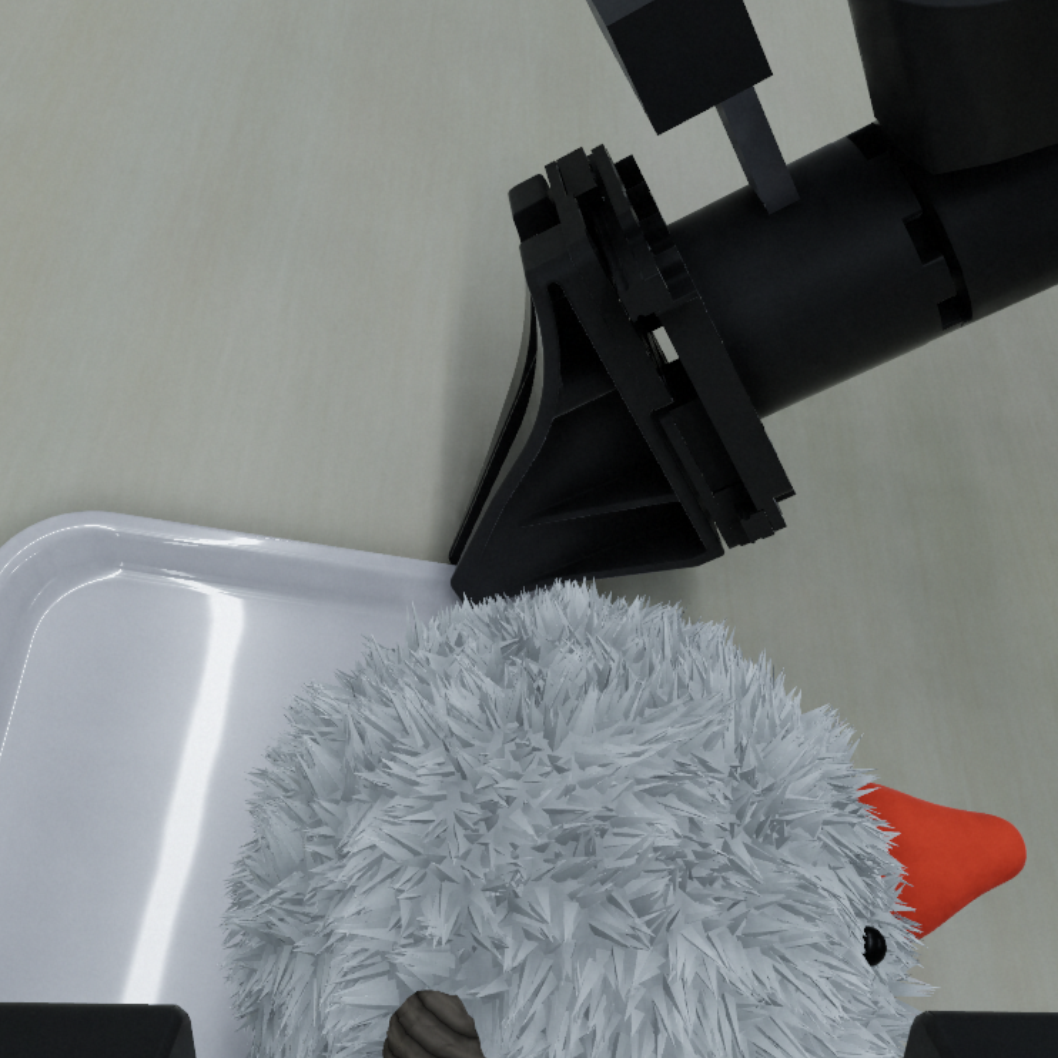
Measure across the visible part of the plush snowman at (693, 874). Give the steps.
Actual span ≈ 12.4 cm
Edges: (234, 874), (1019, 874)
Apparent span = 1019 − 234 = 785 px
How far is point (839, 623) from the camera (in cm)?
40.4
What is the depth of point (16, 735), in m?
0.32
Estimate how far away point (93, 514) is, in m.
0.35
